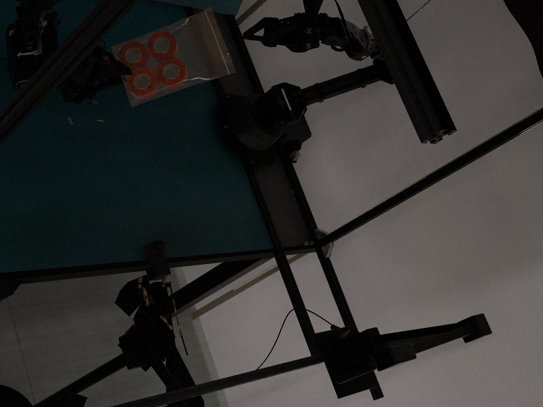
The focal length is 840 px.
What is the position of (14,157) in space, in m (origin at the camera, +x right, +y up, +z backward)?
(-0.506, 0.090, -1.638)

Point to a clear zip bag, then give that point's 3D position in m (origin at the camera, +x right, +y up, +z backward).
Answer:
(159, 68), at (-0.219, 0.266, -1.638)

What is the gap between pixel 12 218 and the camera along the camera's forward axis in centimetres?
157.1

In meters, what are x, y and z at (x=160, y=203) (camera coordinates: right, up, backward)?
(-0.246, -0.001, -1.858)

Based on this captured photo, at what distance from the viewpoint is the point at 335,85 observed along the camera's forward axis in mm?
2098

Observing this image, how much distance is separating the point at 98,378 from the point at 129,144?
520mm

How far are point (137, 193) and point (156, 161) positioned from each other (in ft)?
0.380

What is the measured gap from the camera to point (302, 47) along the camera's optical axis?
1.686m

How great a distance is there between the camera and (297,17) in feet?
5.695

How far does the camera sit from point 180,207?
189.5cm

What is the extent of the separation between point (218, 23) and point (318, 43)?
71.2 cm

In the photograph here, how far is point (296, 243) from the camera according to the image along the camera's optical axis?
7.005 feet

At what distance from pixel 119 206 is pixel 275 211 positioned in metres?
0.495

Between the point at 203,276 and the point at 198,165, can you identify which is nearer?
the point at 198,165

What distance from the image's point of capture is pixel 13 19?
5.919 feet

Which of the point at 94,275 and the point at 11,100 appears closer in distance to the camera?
the point at 11,100

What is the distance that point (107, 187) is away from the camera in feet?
5.806

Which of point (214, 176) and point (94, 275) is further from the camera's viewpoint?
point (214, 176)
